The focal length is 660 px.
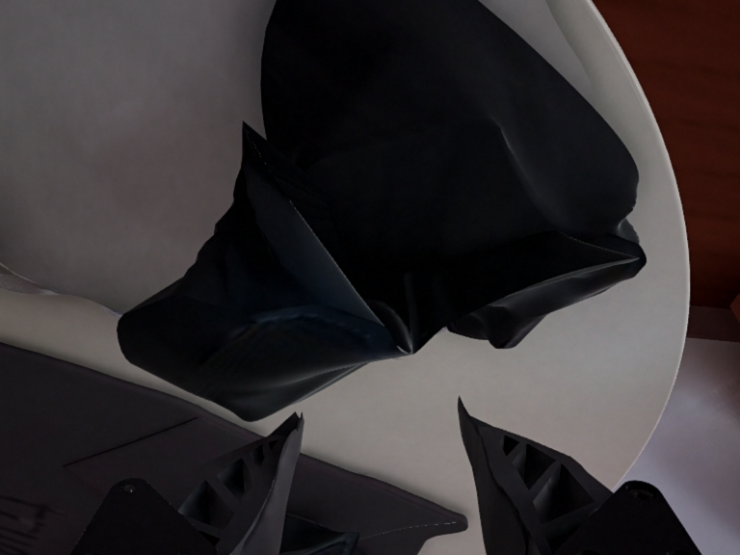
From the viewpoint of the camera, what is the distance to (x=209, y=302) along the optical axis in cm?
17.0

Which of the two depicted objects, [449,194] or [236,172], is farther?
[236,172]

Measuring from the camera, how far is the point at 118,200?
0.300 metres

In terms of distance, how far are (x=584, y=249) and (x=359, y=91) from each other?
10.4 centimetres

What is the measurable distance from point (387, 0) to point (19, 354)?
30.6 centimetres

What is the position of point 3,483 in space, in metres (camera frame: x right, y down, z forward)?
(-0.270, 0.151, 0.489)

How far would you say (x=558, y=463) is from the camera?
0.155m

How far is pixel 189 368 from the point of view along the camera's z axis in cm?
20.0

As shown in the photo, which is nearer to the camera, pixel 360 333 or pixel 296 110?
pixel 360 333

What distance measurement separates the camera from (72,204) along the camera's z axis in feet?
0.984

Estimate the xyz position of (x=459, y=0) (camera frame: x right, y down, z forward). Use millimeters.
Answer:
(32, -101, 241)

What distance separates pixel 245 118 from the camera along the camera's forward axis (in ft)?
0.913

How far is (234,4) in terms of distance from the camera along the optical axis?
0.251 meters

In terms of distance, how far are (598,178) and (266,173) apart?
149mm

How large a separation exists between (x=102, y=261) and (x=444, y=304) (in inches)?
6.92

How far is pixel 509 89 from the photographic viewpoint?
0.798 feet

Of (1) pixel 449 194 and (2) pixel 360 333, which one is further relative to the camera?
(1) pixel 449 194

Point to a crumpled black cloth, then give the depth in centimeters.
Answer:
[223,343], 18.4 centimeters
